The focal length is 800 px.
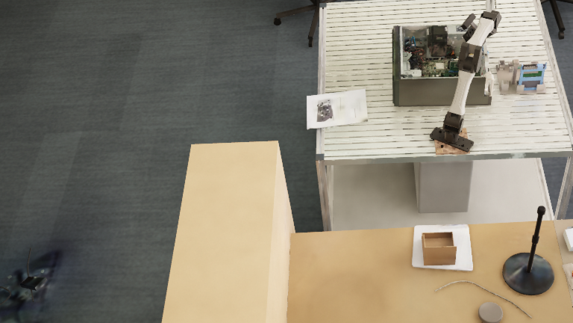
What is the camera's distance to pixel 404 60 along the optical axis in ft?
13.017

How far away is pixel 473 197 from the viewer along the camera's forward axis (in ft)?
14.312

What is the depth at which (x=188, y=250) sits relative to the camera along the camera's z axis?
2.990 m

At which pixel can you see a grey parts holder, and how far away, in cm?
(509,87), 392.0 cm

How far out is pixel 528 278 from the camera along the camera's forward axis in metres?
3.257

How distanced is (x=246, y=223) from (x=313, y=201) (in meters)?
1.637

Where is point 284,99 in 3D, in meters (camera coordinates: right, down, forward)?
(-0.012, -0.404, 5.253)

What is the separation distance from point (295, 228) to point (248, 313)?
1771mm

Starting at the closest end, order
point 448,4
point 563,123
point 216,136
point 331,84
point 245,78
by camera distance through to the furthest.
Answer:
point 563,123 < point 331,84 < point 448,4 < point 216,136 < point 245,78

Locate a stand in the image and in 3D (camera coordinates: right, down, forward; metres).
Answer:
[524,274], at (0.971, 0.462, 3.270)

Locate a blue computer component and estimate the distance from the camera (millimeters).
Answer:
[528,78], 3833 millimeters

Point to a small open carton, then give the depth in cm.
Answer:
(432,247), 327.0 cm

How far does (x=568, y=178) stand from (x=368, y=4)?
1.486 metres

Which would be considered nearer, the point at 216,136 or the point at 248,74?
the point at 216,136

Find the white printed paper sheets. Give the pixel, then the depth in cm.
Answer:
[333, 113], 392.9 cm

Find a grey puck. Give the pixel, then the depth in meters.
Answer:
(487,310), 3.177 meters

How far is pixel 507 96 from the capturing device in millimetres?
3892

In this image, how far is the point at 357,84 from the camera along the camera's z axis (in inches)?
159.85

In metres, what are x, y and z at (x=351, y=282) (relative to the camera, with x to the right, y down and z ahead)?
(0.274, 0.506, 3.358)

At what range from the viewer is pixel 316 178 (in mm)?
4768

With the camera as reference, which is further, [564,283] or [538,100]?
[538,100]

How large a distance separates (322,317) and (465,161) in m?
1.223

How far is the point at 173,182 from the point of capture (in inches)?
191.46
